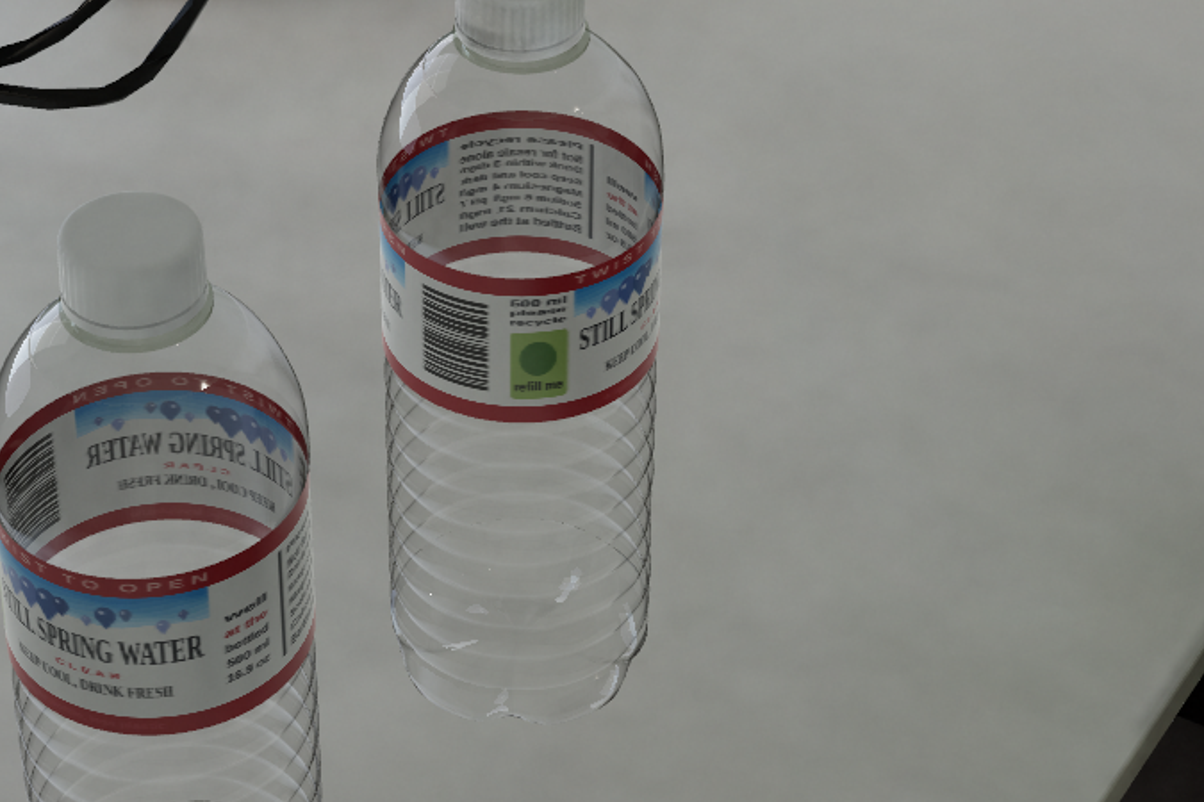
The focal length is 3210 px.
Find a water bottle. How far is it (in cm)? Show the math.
Pixel: (502, 416)
Edge pixels: (383, 372), (655, 372)
Span in the image = 655 - 383 = 272 px
Actual span ≈ 6.2 cm
Distance from the camera = focal length * actual span / span in the image = 3210 * 6.2 / 272 = 73.2 cm
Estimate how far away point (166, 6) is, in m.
1.04
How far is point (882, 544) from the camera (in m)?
0.81
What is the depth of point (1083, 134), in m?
0.97
